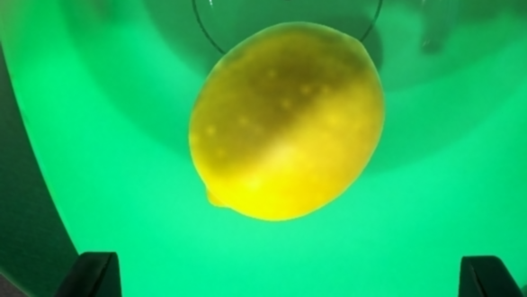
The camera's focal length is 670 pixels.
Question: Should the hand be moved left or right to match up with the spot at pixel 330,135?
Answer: right

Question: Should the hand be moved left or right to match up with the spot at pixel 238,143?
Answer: left

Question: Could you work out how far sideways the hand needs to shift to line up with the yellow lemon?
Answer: 0.4 cm to the right

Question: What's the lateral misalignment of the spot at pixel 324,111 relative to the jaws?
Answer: 0.9 cm to the right

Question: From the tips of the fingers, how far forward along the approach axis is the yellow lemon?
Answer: 4.6 cm

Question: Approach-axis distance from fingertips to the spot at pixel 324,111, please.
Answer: 4.8 cm

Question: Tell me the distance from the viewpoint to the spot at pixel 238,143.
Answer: 17.5 cm

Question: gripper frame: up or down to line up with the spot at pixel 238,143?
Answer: up

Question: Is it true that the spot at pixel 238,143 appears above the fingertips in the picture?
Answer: yes

